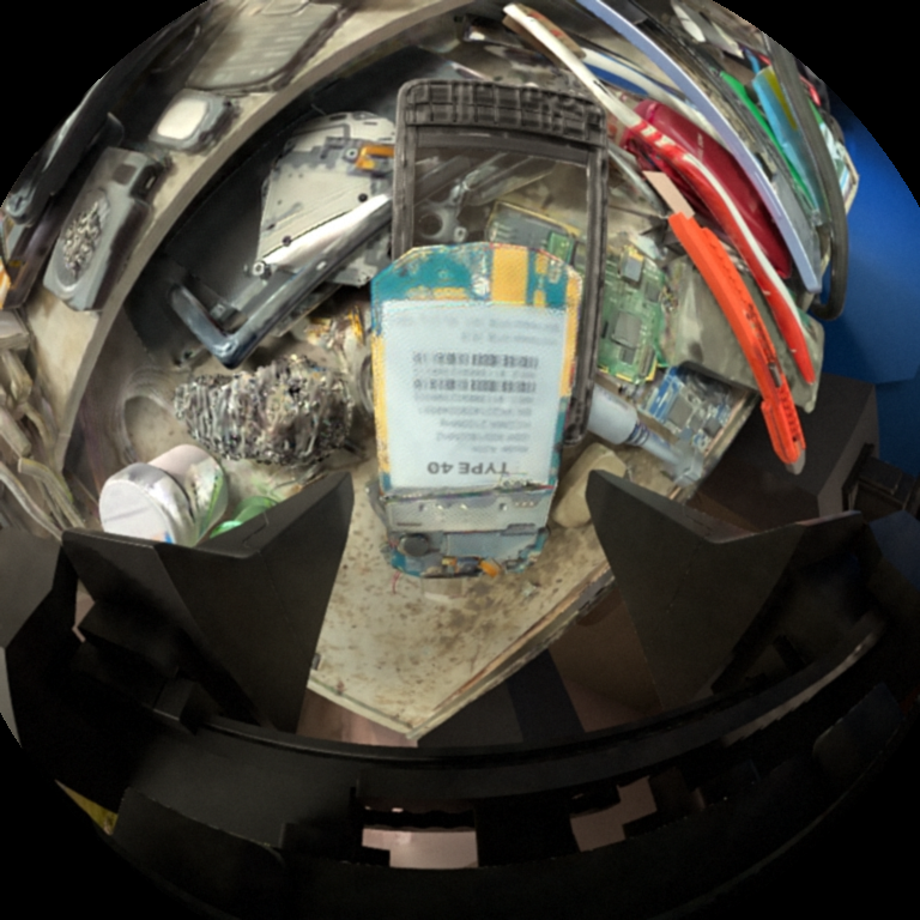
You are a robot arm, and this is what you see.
[INFO] the surface at (629, 418) camera distance: 12.0 cm
[INFO] left/right shift for the red utility knife at (779, 400): right 12.8 cm
[INFO] the phone component at (448, 373) horizontal offset from tool tip: left 0.7 cm
[INFO] the surface at (343, 403) along-axis offset from the gripper tips: 1.3 cm
[INFO] vertical fingertip jog to the red utility knife at (779, 400) in wrist frame: up 3.1 cm
